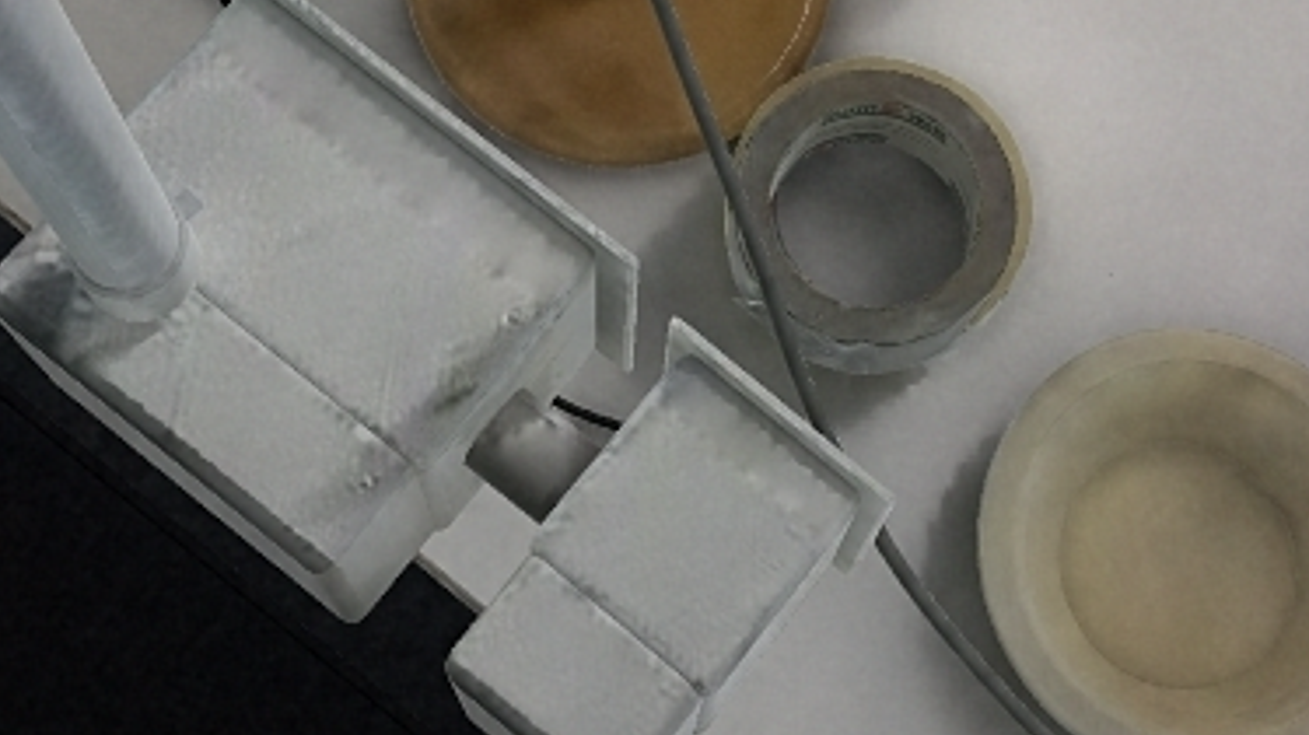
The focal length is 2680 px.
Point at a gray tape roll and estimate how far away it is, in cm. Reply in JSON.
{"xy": [838, 110], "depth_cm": 97.0}
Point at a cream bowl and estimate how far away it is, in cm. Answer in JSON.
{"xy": [1202, 537], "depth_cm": 99.8}
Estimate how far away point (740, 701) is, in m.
0.964
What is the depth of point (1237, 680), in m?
0.980
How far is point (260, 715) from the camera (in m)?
1.648
